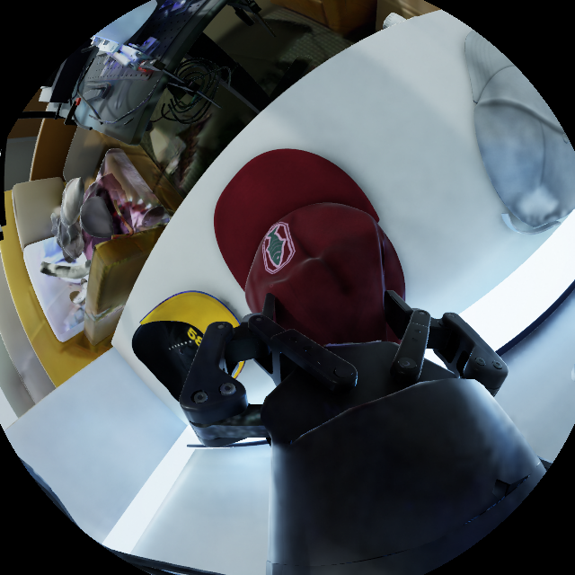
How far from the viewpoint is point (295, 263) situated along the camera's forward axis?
0.164 meters

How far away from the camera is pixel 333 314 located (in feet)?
0.424

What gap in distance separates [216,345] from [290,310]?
6.2 centimetres

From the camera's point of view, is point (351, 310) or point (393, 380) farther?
point (351, 310)

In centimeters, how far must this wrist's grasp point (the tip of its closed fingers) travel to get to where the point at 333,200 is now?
9.6

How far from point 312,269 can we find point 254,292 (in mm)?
71

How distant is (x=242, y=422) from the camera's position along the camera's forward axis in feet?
0.211

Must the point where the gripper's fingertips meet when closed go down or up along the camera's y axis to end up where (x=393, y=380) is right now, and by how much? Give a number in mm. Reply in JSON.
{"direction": "down", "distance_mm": 27}

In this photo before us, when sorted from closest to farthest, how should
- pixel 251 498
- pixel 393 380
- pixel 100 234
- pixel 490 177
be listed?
pixel 393 380, pixel 490 177, pixel 251 498, pixel 100 234

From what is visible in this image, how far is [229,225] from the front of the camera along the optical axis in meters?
0.240

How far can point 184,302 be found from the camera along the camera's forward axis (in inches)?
11.23

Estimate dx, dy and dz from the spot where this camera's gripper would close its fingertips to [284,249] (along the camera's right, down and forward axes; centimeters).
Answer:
(-3.5, -4.0, 1.3)

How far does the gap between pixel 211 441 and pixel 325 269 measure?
107 millimetres

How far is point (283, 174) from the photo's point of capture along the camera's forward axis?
20.1cm

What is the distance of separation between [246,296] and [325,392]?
0.160 m

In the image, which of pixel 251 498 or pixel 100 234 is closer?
pixel 251 498

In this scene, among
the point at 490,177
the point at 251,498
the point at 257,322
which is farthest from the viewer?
the point at 251,498

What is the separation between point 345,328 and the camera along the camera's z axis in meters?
0.128

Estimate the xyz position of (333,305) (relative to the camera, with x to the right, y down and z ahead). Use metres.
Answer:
(0.027, 0.011, 0.127)

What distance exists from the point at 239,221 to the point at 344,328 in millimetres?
168

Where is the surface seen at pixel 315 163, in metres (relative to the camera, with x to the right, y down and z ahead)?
(0.028, -0.123, 0.193)

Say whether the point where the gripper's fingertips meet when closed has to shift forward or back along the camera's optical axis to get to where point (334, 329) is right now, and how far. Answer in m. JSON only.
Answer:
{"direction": "back", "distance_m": 0.037}

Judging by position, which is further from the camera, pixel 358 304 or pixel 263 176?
pixel 263 176

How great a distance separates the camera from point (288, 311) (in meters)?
0.143

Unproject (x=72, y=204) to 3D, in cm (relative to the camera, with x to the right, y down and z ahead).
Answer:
(-81.2, -31.4, 49.7)

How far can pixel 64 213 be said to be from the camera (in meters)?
0.530

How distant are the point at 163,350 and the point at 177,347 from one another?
6.1 centimetres
